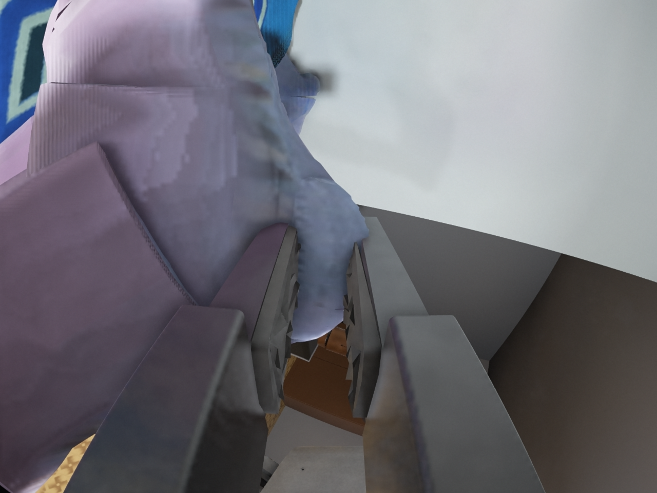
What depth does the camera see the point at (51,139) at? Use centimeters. 3.7
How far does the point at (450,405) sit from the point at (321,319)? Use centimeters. 4.4
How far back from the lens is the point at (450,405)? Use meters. 0.019
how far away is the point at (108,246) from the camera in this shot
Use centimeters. 3.8
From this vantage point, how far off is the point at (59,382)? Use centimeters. 3.2
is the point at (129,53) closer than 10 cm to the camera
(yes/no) yes
